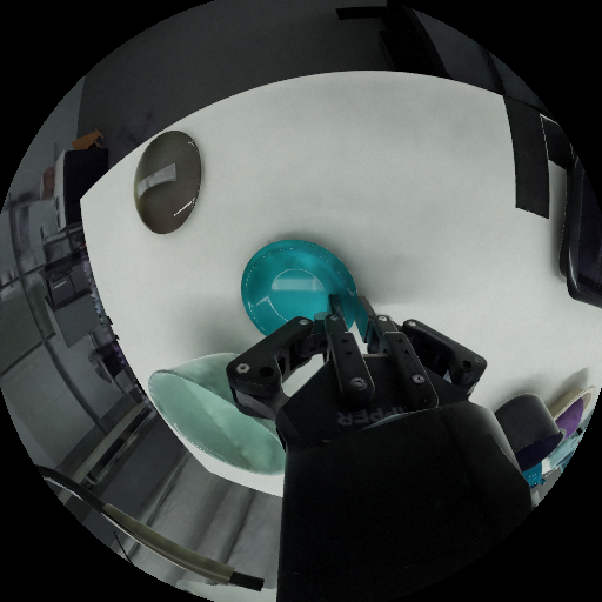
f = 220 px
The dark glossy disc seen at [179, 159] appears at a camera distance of 5.8 in.
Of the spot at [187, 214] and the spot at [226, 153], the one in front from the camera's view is the spot at [226, 153].
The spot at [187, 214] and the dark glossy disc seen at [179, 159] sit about 2.2 in from each other.
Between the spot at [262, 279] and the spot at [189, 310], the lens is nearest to the spot at [262, 279].
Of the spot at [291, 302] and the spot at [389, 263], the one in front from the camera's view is the spot at [389, 263].
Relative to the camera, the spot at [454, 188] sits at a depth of 4.6 in.
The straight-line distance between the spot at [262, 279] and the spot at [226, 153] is 4.6 in.
